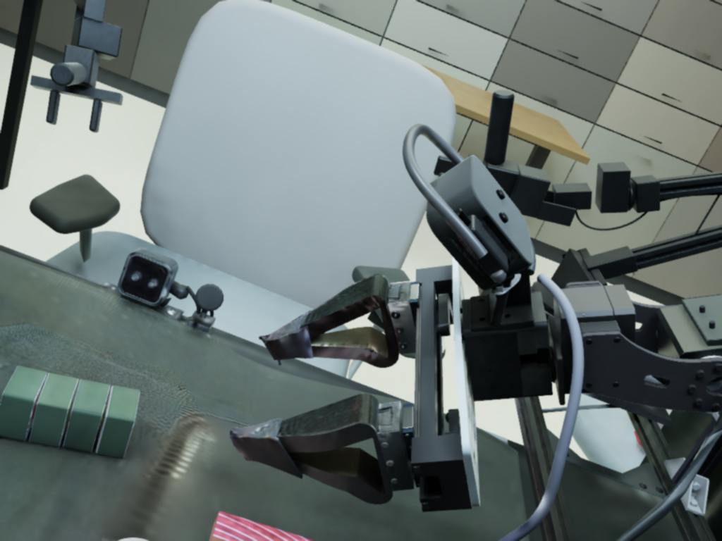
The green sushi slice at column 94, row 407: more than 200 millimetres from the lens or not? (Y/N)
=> Y
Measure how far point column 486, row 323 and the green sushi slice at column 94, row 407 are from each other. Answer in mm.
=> 310
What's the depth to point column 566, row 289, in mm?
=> 367
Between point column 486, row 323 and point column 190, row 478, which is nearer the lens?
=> point column 486, row 323
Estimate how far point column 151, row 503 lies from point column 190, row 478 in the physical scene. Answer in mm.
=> 40
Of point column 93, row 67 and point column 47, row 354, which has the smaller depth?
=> point column 47, row 354
